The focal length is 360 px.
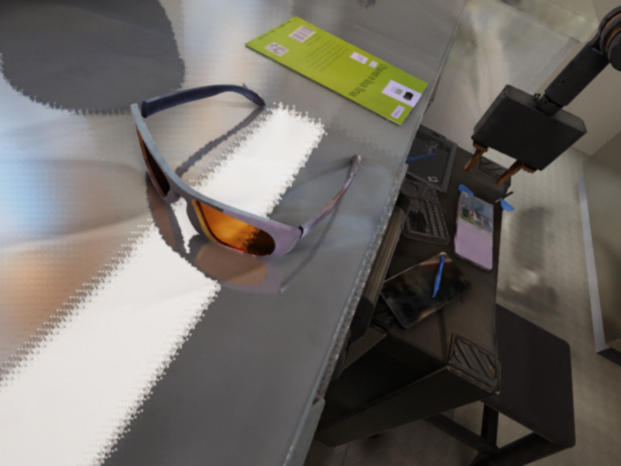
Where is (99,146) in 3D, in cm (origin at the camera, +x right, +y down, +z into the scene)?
(-15.6, -6.4, 26.4)

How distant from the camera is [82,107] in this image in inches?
11.13

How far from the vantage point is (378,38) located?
0.488 m

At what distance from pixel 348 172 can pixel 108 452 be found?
248 millimetres

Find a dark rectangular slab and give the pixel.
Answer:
(407, 307)

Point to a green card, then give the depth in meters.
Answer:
[363, 86], 0.398 meters

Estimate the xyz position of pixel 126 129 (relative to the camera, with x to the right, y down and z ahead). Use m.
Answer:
(-0.144, -0.081, 0.280)

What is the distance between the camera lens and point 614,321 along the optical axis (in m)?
1.460

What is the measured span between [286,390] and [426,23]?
1.929ft

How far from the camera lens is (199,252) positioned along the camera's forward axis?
0.764 feet

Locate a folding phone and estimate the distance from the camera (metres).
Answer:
(479, 249), 0.641 metres

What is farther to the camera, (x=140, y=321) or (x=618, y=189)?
(x=618, y=189)

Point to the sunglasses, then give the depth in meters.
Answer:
(275, 236), 0.215 meters

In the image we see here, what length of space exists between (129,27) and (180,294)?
305 mm

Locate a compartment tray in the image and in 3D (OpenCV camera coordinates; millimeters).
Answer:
(438, 237), at (223, 8, 625)

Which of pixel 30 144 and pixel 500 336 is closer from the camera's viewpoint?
pixel 30 144

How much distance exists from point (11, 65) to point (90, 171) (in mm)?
136

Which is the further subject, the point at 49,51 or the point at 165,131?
the point at 49,51

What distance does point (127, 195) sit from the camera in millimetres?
245

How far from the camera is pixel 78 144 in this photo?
26.0 cm

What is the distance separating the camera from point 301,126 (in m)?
0.335

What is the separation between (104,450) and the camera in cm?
16.3
